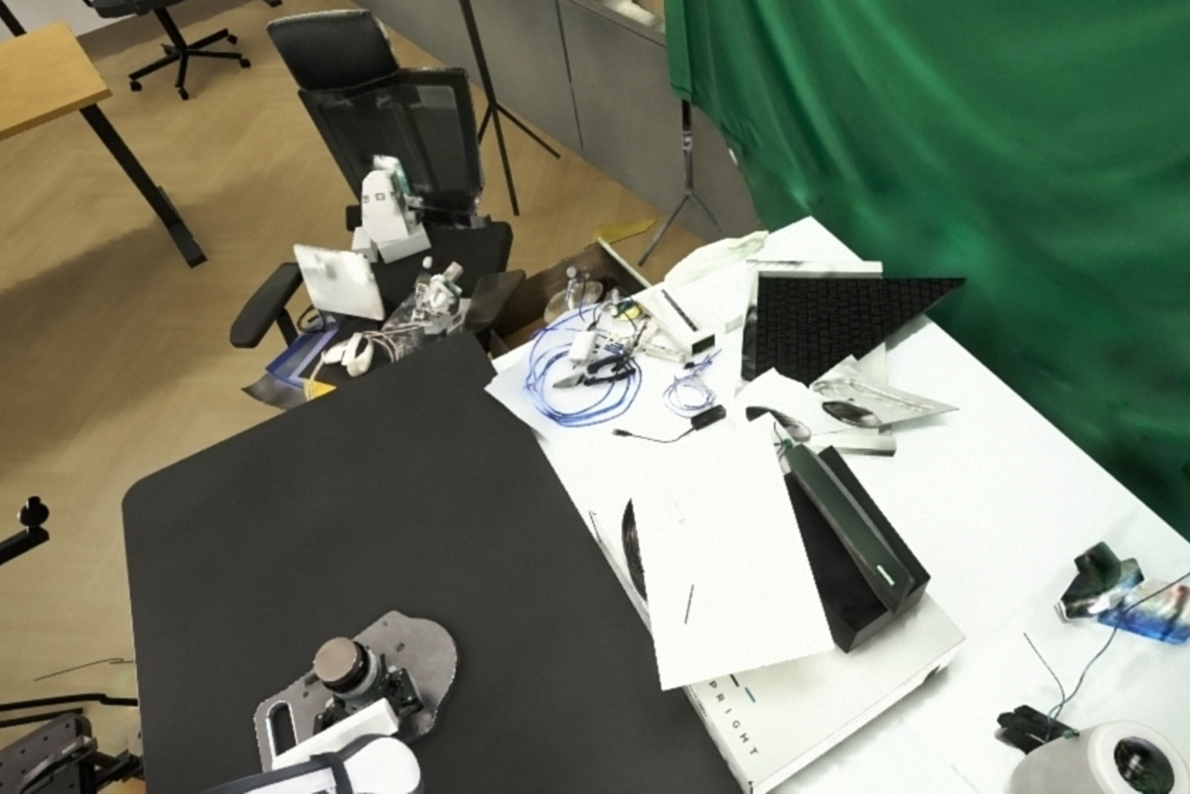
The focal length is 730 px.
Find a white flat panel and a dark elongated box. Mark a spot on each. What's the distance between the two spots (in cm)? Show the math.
White flat panel: pixel (729, 559), depth ~ 93.0 cm
Dark elongated box: pixel (874, 567), depth ~ 84.7 cm
Offset in the image plane ~ 15.8 cm
Depth offset = 93.0 - 84.7 = 8.3 cm
Distance = sqrt(offset in the image plane**2 + depth offset**2) = sqrt(15.8**2 + 8.3**2) = 17.8 cm
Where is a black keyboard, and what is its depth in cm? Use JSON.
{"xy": [807, 333], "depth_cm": 135.3}
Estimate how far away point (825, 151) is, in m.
1.638
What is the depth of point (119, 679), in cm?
184.7
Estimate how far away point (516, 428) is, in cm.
132.2
